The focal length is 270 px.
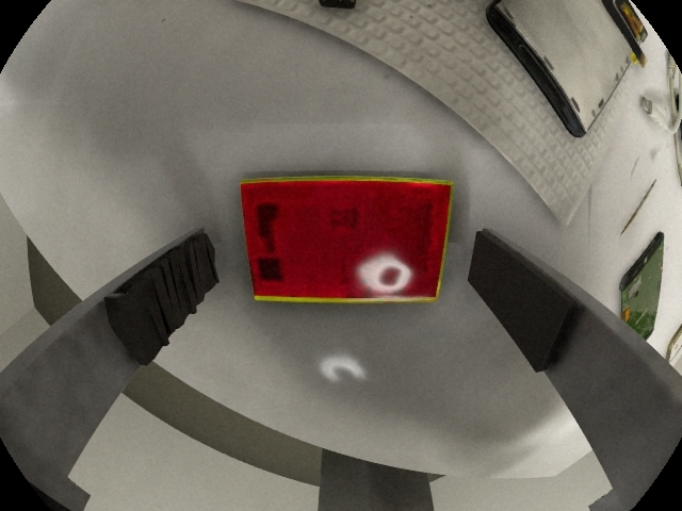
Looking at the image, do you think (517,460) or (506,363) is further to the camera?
(517,460)

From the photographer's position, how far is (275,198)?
0.294 feet

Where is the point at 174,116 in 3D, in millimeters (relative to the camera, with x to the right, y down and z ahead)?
(-66, -55, 81)

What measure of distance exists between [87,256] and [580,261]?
27.6cm

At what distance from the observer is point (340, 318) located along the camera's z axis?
11.4 cm

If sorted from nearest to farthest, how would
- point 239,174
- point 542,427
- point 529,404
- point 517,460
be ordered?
point 239,174 → point 529,404 → point 542,427 → point 517,460

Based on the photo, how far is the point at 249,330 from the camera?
0.119m

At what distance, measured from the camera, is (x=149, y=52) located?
6.9 centimetres

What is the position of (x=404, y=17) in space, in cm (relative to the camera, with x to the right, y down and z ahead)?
(2.2, -8.4, 6.5)

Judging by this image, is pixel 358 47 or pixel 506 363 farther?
pixel 506 363

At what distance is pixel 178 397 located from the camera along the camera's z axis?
1302mm

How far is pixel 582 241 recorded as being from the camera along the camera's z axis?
0.319 ft

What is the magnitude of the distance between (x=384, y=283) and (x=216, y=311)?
78mm

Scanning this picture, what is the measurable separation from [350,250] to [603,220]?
13.8 cm

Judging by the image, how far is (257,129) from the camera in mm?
85

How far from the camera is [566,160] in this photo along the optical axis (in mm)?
81

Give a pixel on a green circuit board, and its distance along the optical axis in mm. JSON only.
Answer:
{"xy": [634, 299], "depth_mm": 107}

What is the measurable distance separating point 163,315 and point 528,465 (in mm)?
435
